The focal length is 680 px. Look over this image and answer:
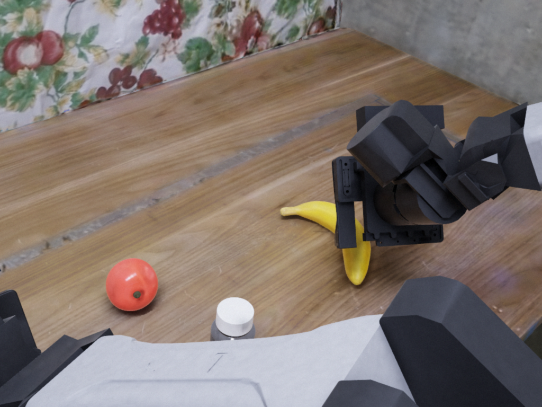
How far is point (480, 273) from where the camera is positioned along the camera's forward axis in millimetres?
890

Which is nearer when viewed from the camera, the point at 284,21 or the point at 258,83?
the point at 258,83

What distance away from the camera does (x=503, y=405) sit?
236mm

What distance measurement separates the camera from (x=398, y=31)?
145.4 cm

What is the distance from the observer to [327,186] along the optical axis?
101.1 centimetres

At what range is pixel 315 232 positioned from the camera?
0.920 m

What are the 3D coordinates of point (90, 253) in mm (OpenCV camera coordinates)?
(-222, 61, 837)

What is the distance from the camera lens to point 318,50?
1410 millimetres

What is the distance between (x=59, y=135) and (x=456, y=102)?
72.3 centimetres

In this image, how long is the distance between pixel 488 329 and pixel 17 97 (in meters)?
0.924

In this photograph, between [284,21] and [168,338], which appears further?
[284,21]

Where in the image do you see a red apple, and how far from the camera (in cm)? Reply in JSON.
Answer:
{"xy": [123, 283], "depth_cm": 73.2}

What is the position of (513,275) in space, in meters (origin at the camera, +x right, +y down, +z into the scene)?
(0.318, 0.095, 0.894)

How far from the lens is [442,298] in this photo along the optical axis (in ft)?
0.801

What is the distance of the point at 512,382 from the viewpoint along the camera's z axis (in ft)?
0.769

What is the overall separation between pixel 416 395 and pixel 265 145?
848 mm

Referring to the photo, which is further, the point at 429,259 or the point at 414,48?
the point at 414,48

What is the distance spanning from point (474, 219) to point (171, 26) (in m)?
0.600
